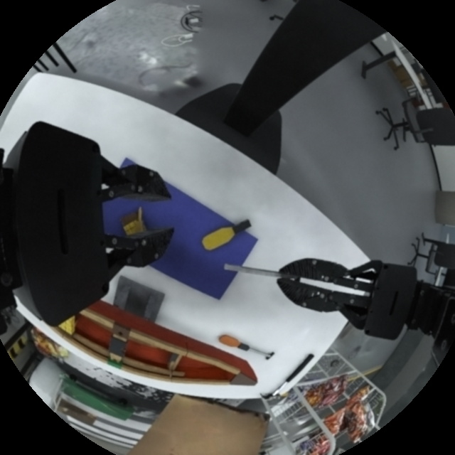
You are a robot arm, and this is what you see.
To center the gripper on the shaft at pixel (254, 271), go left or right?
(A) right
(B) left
A
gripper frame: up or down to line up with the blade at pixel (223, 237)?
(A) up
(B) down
B
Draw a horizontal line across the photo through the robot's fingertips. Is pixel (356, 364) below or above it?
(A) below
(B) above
A
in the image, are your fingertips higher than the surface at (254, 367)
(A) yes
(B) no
A
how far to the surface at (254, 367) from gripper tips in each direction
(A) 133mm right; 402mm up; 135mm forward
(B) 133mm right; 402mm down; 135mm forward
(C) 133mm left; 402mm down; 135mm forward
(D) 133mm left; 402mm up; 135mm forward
B
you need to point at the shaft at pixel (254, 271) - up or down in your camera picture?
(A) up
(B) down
B
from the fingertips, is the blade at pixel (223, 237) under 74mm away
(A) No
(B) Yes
A
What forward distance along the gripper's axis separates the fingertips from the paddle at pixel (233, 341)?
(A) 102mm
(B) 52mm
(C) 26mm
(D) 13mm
A
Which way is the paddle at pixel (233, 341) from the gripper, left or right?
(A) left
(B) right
B
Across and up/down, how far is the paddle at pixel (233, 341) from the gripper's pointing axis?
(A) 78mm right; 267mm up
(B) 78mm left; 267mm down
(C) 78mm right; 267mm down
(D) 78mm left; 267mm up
C
